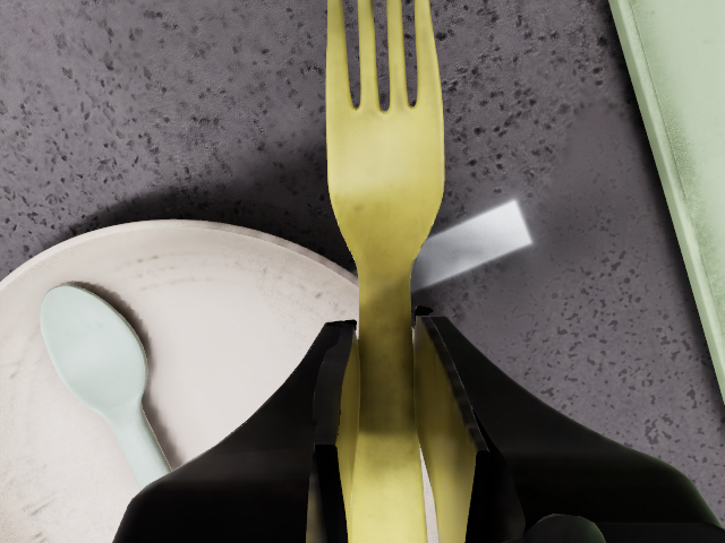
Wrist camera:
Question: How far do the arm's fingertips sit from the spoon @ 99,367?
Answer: It's 13.0 cm.

